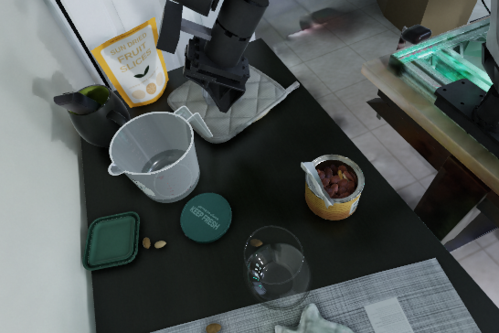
The translucent jug located at <174, 167> to the round green disc located at <204, 209>, how far?
1: 4.2 inches 2: 7.8 inches 3: 2.3 inches

1

The clear round glass located at <270, 254> to the yellow tin located at <347, 205>, how far?
1: 2.8 inches 2: 5.3 inches

2

The green square lid located at <115, 251> to the orange pouch bag located at <141, 85>, how far?
1: 13.8 inches 2: 7.8 inches

1

What's the minimum gripper opening that fits around the round green disc?
1: 3.4 inches 2: 1.5 inches 3: 2.3 inches

1

Grasp planning: width of the yellow tin located at <347, 205>?
1: 5.2 inches 2: 2.3 inches 3: 1.5 inches 4: 3.4 inches

4

What does the green square lid measure across?
1: 34.6 inches 2: 7.7 inches 3: 3.6 inches 4: 16.3 inches

3

Find the depth of the green square lid.
1: 20.3 inches 2: 9.5 inches 3: 43.2 inches 4: 4.5 inches

1

Depth to the yellow tin located at <347, 205>, please.
1: 18.3 inches 2: 31.6 inches

1

